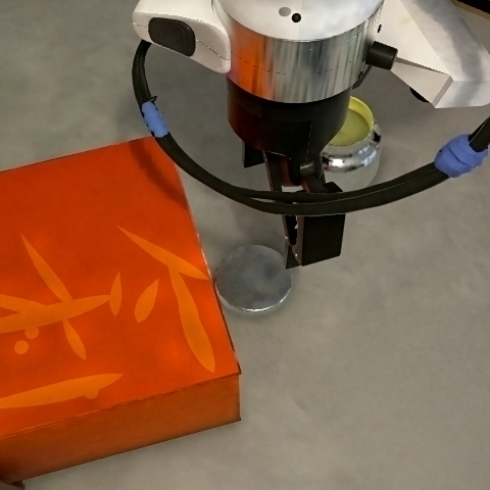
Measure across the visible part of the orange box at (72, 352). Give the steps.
Real size ≈ 23.1 cm
Edges: (19, 166), (102, 458)
Apparent size = √((102 - 19)² + (458 - 166)²) = 304 px
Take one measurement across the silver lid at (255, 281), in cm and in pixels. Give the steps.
Real size ≈ 6.3 cm
Edges: (215, 281), (291, 281)
Apparent size = 291 - 215 = 76 px
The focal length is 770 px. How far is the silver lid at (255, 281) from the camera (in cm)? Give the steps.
Distance = focal length × real size / apparent size = 770 × 6.3 / 76 = 63.8 cm
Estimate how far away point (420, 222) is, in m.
0.675
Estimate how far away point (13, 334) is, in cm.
53.2
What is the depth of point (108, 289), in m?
0.545
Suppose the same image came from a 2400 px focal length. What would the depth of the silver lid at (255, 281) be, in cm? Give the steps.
Distance = focal length × real size / apparent size = 2400 × 6.3 / 76 = 198.9 cm
